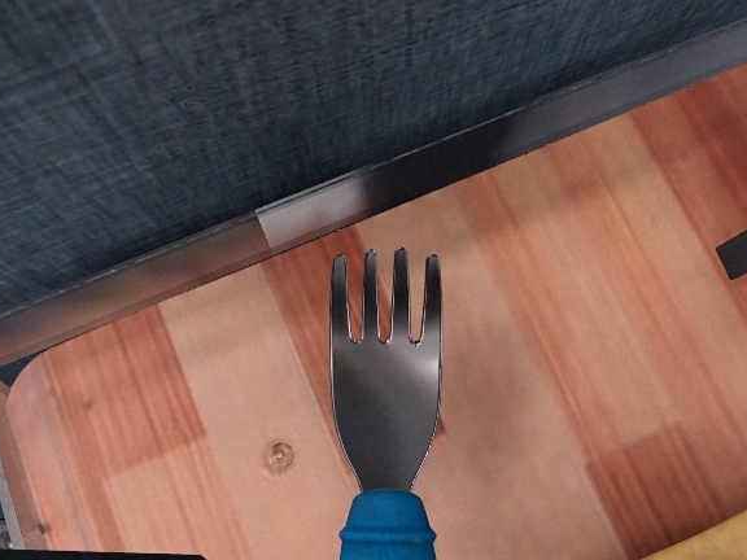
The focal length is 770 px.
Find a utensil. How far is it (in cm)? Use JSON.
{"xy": [394, 415], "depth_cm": 16.2}
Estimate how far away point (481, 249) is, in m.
0.23
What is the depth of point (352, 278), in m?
0.22
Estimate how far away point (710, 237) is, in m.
0.23
